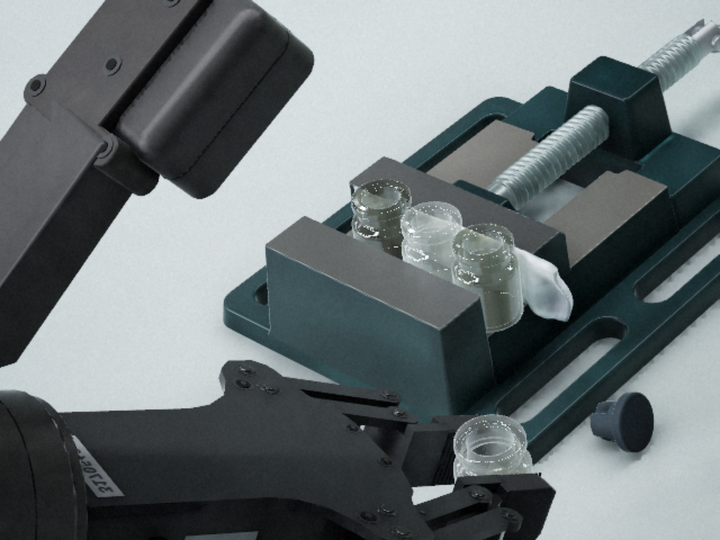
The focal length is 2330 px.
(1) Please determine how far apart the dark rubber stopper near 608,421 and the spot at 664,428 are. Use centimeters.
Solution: 2.2cm
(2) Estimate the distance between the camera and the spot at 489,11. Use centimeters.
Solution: 94.8cm
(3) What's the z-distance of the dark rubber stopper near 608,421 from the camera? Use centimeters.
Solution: 72.7cm
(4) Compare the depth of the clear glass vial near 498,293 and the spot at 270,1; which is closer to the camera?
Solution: the clear glass vial near 498,293
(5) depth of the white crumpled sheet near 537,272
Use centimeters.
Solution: 73.8cm
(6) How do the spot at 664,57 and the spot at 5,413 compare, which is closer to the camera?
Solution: the spot at 5,413
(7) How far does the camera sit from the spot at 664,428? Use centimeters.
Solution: 73.9cm
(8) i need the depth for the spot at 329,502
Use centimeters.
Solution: 57.2cm
